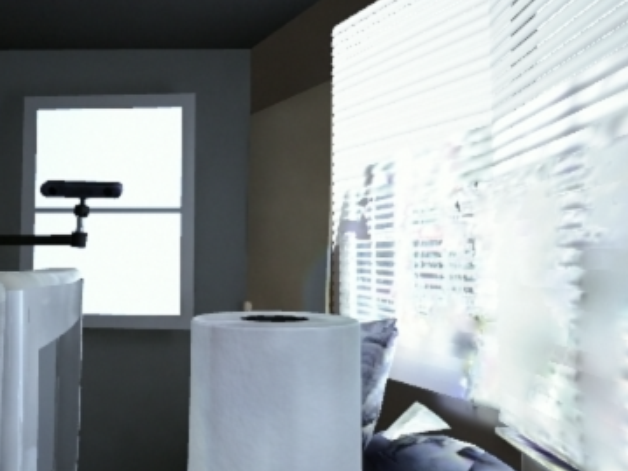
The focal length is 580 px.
**Less than 7 inches between the lens and the paper towel roll @ x=294, y=421? True or false?**
false

**From the camera's viewpoint, is the spot at x=233, y=351 closer in than the spot at x=404, y=468? True or false?**
true

**please estimate depth for the spot at x=317, y=470
Measure in inches.**
11.9 inches

**Camera-to-spot at x=362, y=372 range (inches)?**
62.7 inches

**How far does the camera sit from the spot at x=340, y=363 (inches)?**
12.3 inches

**How much distance separates the camera from the spot at x=44, y=333 (inches)?**
15.1 inches

**Depth to the spot at x=291, y=356, please. Measure in inches.**
11.8 inches

